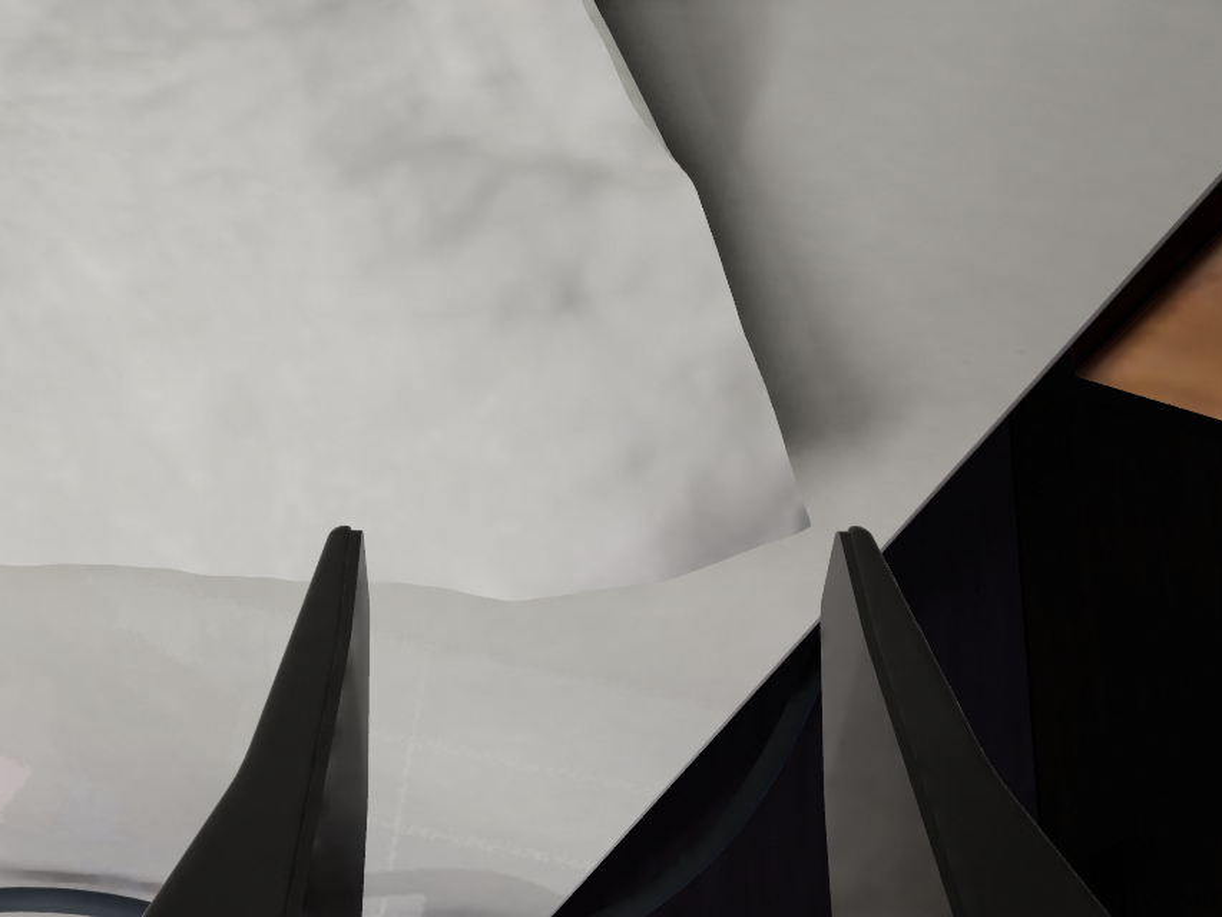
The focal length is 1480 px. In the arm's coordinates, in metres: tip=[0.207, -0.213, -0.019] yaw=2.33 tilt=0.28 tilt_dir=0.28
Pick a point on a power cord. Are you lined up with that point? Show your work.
Power cord: pixel (699, 860)
Where the gripper would land: (657, 13)
Gap right in the picture ≈ 0.045 m
Gap up in the picture ≈ -0.386 m
Picture right, in the arm's axes = (cos(yaw), sin(yaw)) = (cos(2.33), sin(2.33)) = (-0.688, 0.725)
Picture up, in the arm's axes = (-sin(yaw), cos(yaw)) = (-0.725, -0.688)
Move = gap right × picture right + gap up × picture up = 0.045 × (-0.688, 0.725) + (-0.386) × (-0.725, -0.688) = (0.249, 0.298) m
New position = tip + move = (0.207, -0.213) + (0.249, 0.298) = (0.456, 0.085) m
Length of the move = √(0.249² + 0.298²) = 0.388 m
Lined up (within 0.02 m)? 0.388 ≥ 0.02, so no
